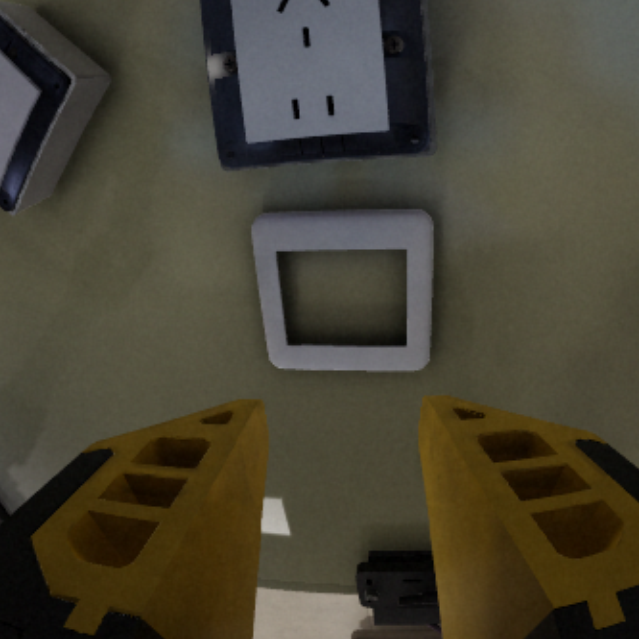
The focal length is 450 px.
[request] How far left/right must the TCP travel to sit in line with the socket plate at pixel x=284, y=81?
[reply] left by 0.8in
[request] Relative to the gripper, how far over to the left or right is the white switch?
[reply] left by 5.6in
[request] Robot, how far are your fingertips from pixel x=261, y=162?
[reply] 4.4in
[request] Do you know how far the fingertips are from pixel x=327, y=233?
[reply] 4.9in
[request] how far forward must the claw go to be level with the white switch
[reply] 4.6in
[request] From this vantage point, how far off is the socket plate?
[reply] 6.0in
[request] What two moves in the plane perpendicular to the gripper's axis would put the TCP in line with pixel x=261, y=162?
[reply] left by 1.2in, up by 1.2in
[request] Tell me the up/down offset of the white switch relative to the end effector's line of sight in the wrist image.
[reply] up by 2.3in
